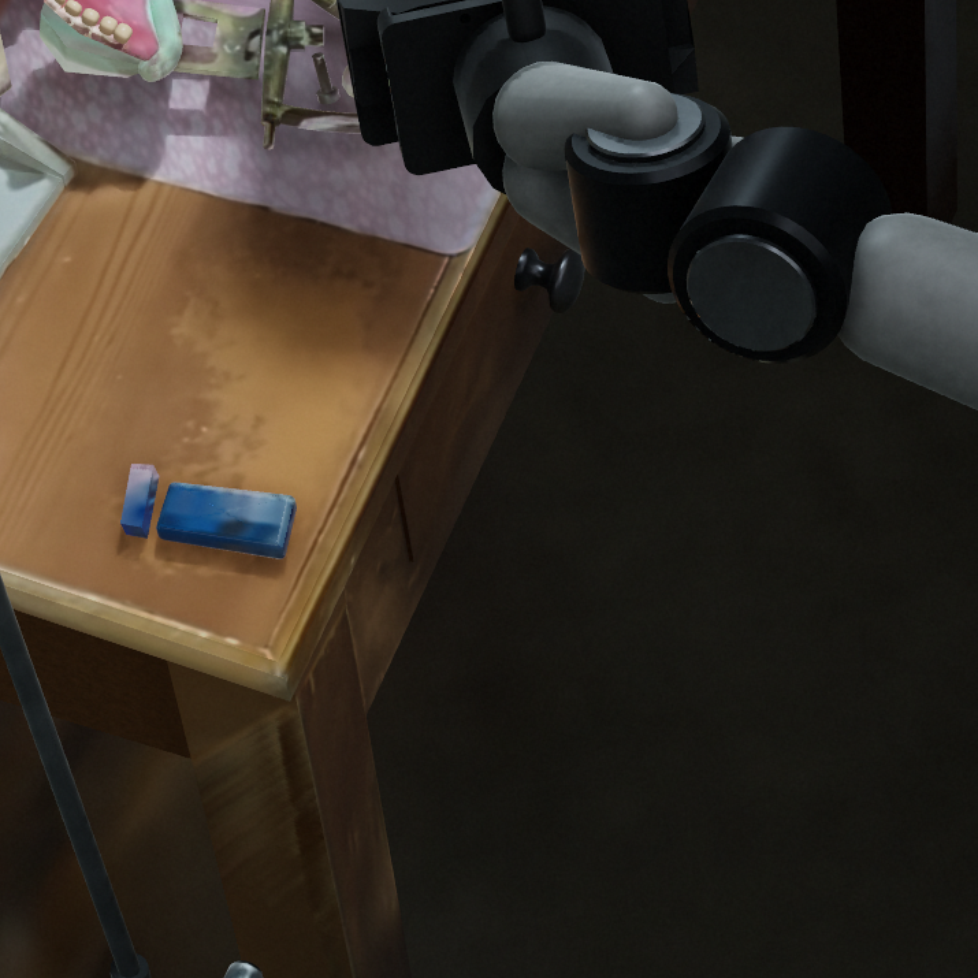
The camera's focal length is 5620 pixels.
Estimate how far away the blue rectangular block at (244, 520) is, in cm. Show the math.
Physical span ≈ 5.2 cm
Edge pixels: (162, 507), (292, 528)
Span in the image = √((292 - 162)² + (528 - 507)²) = 132 px
Distance = focal length · physical span / span in the image = 5620 · 5.2 / 132 = 221.4 cm
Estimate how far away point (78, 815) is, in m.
2.194
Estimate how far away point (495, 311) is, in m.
2.288
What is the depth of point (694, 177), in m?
1.927
